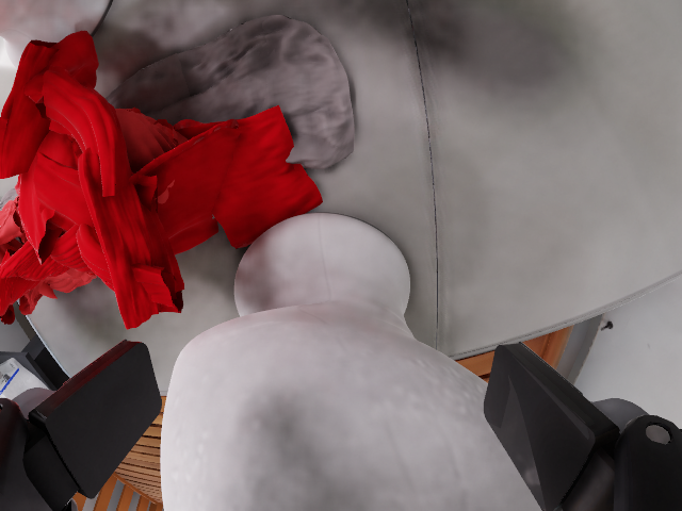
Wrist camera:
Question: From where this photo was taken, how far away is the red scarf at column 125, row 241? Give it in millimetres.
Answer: 122 mm

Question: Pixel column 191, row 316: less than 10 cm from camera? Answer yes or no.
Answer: No

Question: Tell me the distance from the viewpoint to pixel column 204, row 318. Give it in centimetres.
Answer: 29.1 cm

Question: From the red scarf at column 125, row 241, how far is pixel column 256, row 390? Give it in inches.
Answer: 3.8 in

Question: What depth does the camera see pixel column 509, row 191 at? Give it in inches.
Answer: 9.6 in

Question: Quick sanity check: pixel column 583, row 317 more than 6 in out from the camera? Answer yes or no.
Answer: Yes

